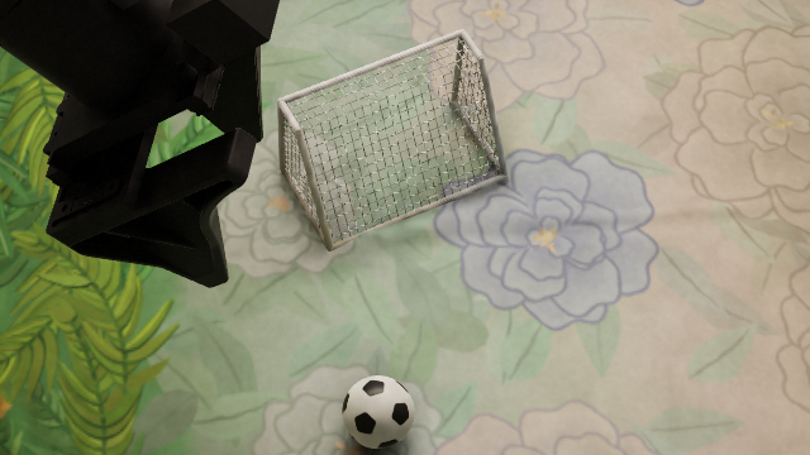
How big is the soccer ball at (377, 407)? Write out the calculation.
Physical span ≈ 3.5 cm
Opposite edges: (377, 375), (377, 448)
Span in pixels = 448 - 375 = 73 px
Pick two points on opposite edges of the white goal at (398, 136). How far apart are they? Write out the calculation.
Physical span ≈ 11.9 cm
Opposite edges: (287, 181), (493, 99)
Span in pixels = √((493 - 287)² + (181 - 99)²) = 222 px
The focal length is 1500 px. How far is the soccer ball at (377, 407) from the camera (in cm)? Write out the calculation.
Depth = focal length × physical span / span in pixels = 1500 × 3.5 / 73 = 71.9 cm
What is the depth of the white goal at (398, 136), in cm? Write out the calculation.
Depth = focal length × physical span / span in pixels = 1500 × 11.9 / 222 = 80.4 cm
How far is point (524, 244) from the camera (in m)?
0.81
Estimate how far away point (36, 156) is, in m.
0.82
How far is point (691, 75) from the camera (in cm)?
87.9
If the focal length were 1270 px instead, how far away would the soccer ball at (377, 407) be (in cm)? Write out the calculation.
Depth = focal length × physical span / span in pixels = 1270 × 3.5 / 73 = 60.9 cm
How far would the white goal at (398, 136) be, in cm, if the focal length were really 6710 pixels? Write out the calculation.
Depth = focal length × physical span / span in pixels = 6710 × 11.9 / 222 = 359.7 cm
